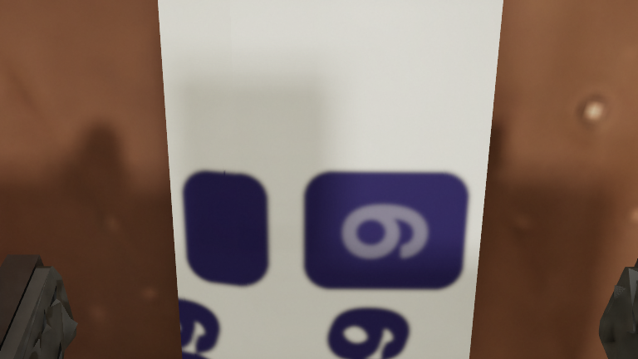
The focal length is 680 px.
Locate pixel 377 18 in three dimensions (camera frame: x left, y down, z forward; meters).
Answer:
(-0.009, -0.026, 0.108)

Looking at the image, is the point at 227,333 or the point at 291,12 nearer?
the point at 291,12

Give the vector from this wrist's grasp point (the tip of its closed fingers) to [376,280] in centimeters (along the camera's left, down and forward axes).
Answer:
(-0.8, 0.1, 2.6)

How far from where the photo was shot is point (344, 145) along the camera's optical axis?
11.5 cm

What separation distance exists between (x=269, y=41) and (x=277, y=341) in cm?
5.6

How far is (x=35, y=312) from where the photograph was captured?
0.284 feet

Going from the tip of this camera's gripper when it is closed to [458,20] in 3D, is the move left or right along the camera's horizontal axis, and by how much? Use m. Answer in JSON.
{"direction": "right", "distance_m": 0.019}

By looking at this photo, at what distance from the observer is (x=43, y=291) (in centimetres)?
8.9

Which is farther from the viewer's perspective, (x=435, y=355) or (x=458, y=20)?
(x=435, y=355)

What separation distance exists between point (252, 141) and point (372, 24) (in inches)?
1.09

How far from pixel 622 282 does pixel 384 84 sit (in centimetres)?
4.7

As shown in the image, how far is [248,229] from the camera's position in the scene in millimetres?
120

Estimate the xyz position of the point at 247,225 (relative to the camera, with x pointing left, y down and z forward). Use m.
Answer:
(0.013, 0.008, 0.120)

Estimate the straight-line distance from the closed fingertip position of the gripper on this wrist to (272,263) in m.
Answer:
0.03

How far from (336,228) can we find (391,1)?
0.04 metres

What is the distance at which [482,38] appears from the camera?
0.359 feet

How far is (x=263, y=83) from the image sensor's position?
0.366 feet

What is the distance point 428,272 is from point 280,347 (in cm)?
3.1

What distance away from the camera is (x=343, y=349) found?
0.13 metres

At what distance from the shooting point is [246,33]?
0.11 meters

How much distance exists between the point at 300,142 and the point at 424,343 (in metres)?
0.05

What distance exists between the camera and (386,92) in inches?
4.42

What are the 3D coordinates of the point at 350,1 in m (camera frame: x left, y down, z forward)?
(-0.005, -0.028, 0.107)
